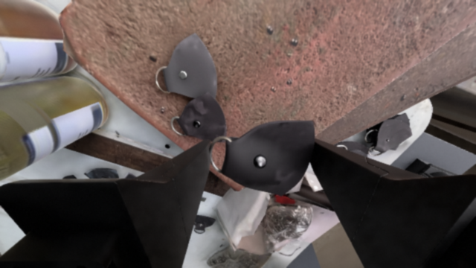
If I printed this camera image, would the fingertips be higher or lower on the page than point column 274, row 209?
Higher.
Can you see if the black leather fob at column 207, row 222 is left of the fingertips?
Yep.
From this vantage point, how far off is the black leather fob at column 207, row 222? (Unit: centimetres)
36 cm.
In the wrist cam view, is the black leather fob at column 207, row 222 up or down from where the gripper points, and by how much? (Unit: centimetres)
27 cm down.
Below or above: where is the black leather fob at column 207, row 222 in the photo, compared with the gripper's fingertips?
Below.
